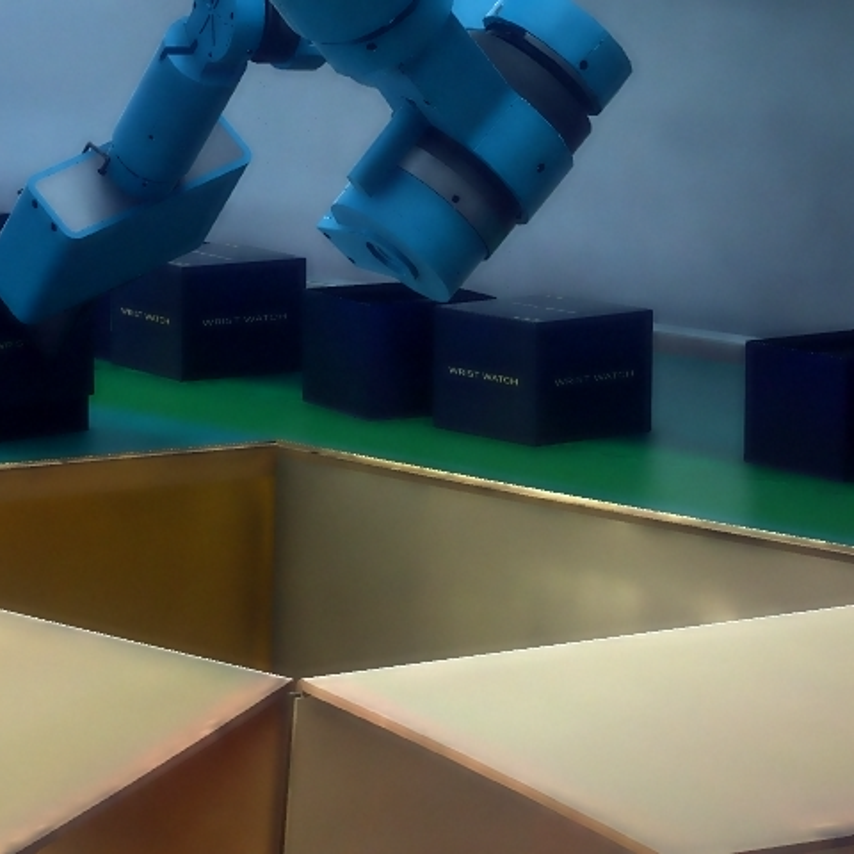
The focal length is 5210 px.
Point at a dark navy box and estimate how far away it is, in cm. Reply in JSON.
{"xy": [513, 360], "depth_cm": 302.4}
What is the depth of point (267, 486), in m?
2.565
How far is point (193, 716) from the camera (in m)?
1.925
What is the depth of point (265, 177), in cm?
370.3
